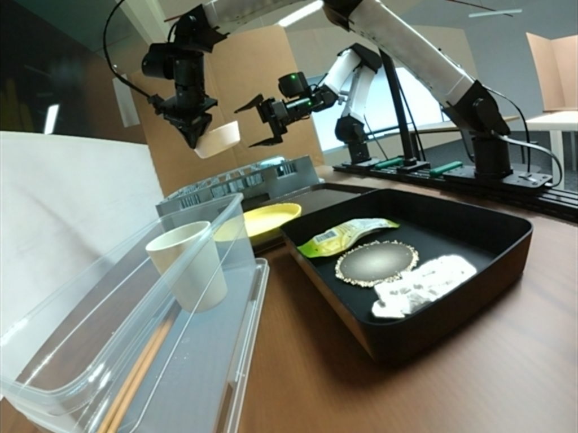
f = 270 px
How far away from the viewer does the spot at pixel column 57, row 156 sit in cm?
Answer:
45
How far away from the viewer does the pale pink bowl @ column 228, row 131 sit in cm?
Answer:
54
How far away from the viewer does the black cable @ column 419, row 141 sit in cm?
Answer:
60
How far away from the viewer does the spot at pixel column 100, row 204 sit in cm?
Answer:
62
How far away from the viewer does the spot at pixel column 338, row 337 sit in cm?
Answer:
20
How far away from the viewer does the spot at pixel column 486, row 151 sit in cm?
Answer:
32
